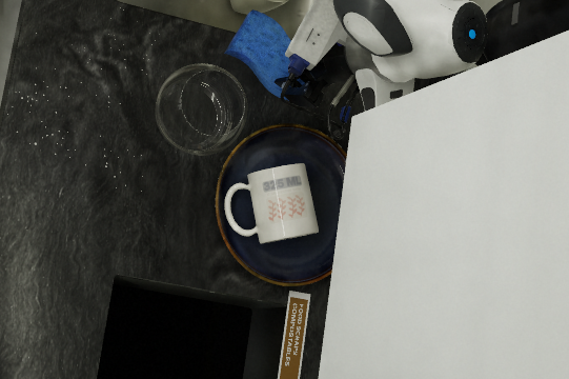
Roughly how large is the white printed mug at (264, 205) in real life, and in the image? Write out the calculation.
Real span ≈ 12.0 cm
Opposite edges: (225, 214), (312, 196)
Span in pixels = √((312 − 225)² + (214 − 196)²) = 89 px
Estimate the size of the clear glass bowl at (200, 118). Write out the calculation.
Real span ≈ 12.1 cm
Opposite edges: (157, 94), (244, 123)
Span in pixels = √((244 − 157)² + (123 − 94)²) = 92 px
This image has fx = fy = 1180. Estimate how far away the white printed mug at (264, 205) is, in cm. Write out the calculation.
Distance from the camera = focal length × real span ÷ span in pixels = 1180 × 12.0 ÷ 89 = 159.1 cm
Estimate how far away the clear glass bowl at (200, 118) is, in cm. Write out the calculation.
Distance from the camera = focal length × real span ÷ span in pixels = 1180 × 12.1 ÷ 92 = 155.2 cm
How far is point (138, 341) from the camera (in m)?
2.291
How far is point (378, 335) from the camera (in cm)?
104.8
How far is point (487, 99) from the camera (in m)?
0.961
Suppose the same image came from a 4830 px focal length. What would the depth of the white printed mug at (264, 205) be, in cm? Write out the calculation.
Distance from the camera = focal length × real span ÷ span in pixels = 4830 × 12.0 ÷ 89 = 651.2 cm
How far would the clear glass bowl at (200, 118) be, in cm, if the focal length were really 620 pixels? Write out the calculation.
Distance from the camera = focal length × real span ÷ span in pixels = 620 × 12.1 ÷ 92 = 81.5 cm
